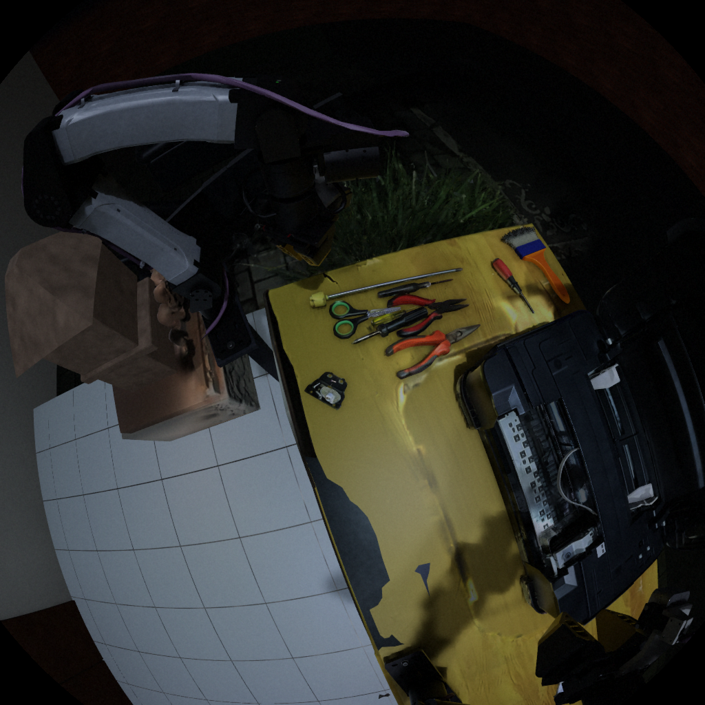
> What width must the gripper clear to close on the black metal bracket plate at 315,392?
5.5 cm.
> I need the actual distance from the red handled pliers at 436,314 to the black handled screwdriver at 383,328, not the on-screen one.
10.0 cm.
